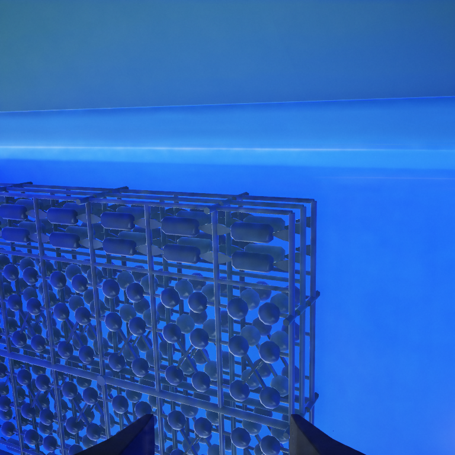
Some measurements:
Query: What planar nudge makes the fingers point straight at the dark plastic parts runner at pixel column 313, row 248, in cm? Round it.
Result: right: 4, up: 6
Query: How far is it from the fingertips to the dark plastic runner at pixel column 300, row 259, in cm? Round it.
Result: 7
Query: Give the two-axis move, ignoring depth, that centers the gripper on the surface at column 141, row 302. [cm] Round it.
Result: left: 4, up: 2
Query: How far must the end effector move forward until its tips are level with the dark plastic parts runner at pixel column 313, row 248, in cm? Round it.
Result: 4
